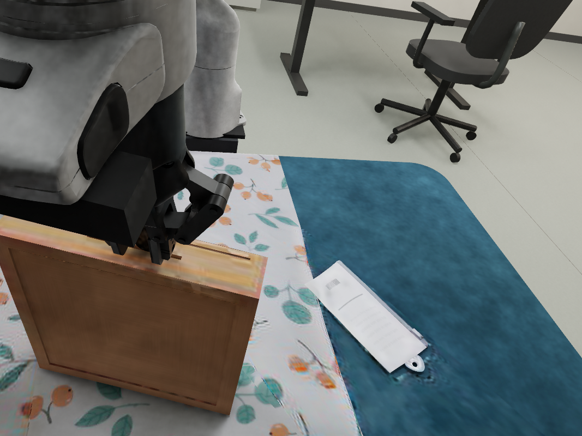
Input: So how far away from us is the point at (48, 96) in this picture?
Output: 12.7 cm.
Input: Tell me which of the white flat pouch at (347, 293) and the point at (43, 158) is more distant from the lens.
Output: The white flat pouch at (347, 293).
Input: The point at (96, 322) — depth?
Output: 38.7 cm.
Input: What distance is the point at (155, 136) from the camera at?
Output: 19.5 cm.
